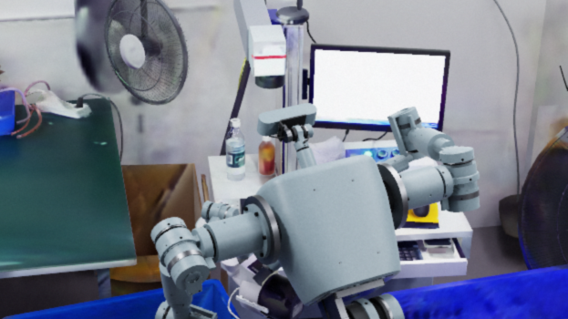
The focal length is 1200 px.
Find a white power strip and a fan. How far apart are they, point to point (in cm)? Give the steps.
White power strip: at (68, 111), depth ≈ 453.5 cm
Fan: at (148, 70), depth ≈ 428.1 cm
Difference in the image plane ≈ 33.7 cm
Depth difference = 453.5 − 428.1 = 25.4 cm
Straight-line distance = √(difference in the image plane² + depth difference²) = √(33.7² + 25.4²) = 42.2 cm
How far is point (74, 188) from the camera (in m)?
4.061
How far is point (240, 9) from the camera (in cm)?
379.0
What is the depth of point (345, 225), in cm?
278.5
